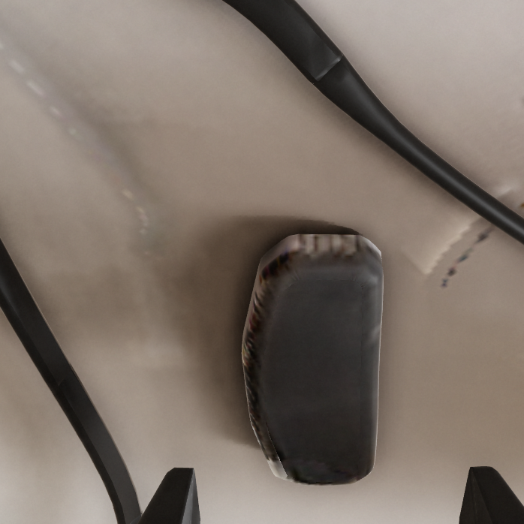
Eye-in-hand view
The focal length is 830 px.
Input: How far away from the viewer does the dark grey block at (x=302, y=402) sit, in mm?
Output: 127 millimeters
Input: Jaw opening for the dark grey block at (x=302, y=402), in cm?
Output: 2 centimeters
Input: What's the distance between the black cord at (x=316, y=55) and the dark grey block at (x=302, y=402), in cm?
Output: 6 centimeters
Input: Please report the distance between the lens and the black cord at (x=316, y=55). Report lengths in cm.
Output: 9 centimeters
